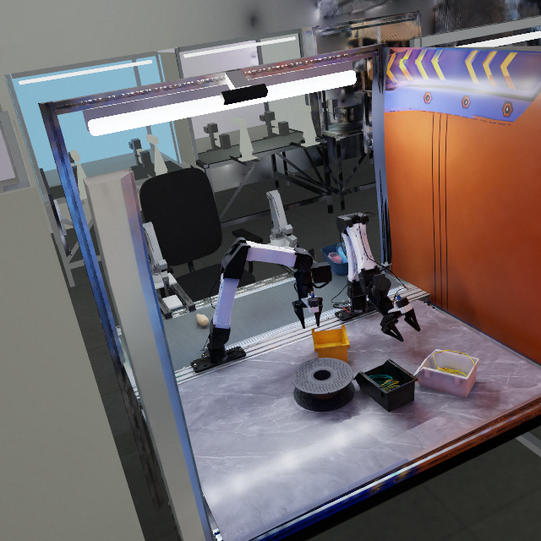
In this picture, how far from the camera is the black bin near 401,392 (meters)? Just the number.
1.72

Range to the white bin near 447,381 (meters)? Just the number.
1.75

Let me know whether the yellow bin near 336,338 is farther from the camera than 5 m.
no

Please compare the grey round spool near 318,376 and the spot at 144,374 and say which is nearer to the camera.
spot at 144,374

distance camera the spot at 357,446
Answer in meters. Just the number.
1.62

From the grey round spool near 318,376, how far is the spot at 357,446 (meters)? Just the number.
0.31

Judging by depth only, is the spot at 415,182 nearer to the viewer than the spot at 420,411?
no

Is it the spot at 521,421 or the spot at 150,478 that's closer to the camera?
spot at 521,421

